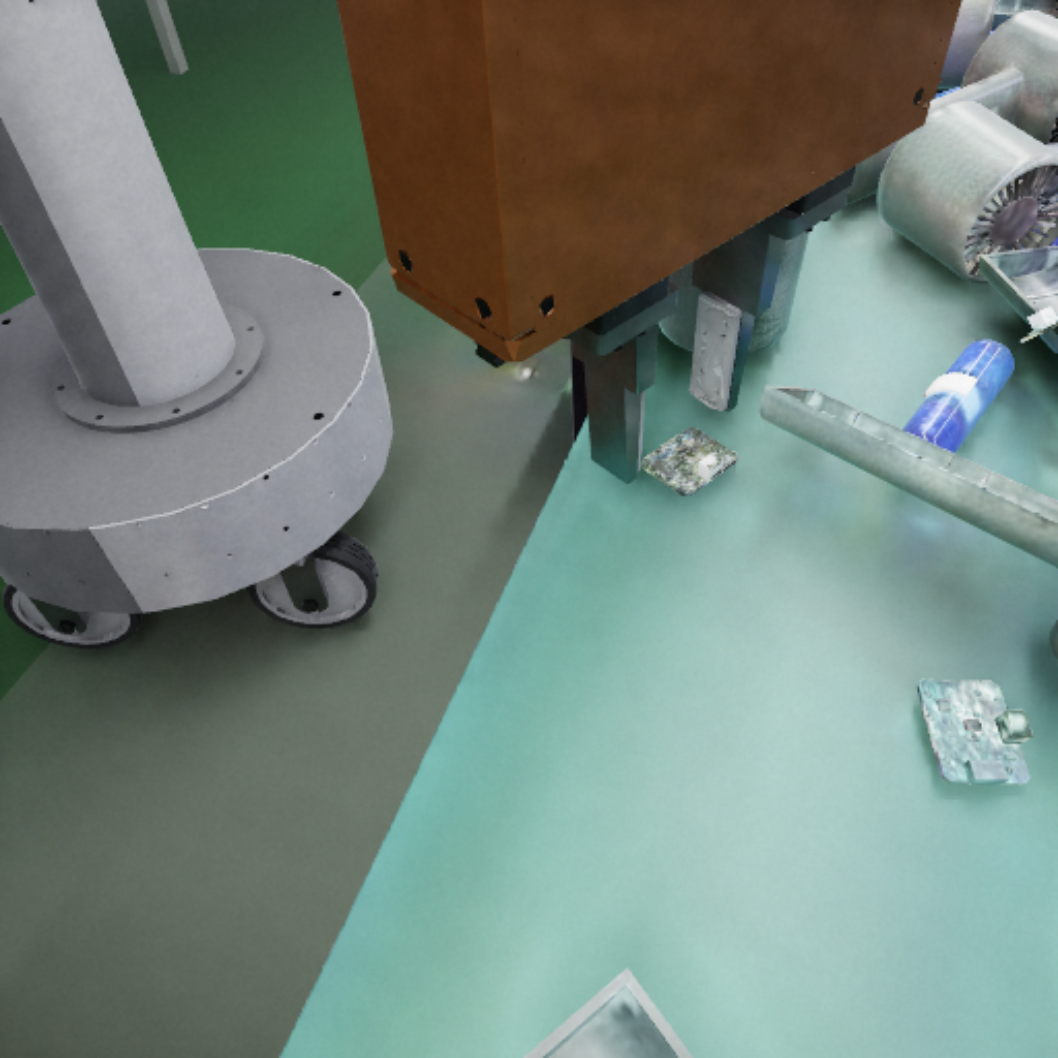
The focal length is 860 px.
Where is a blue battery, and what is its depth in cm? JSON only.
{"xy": [966, 387], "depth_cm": 27.7}
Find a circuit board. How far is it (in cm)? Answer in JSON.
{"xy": [699, 451], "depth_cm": 28.7}
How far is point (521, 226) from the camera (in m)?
0.158
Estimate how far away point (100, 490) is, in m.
0.905
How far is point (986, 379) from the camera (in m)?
0.284
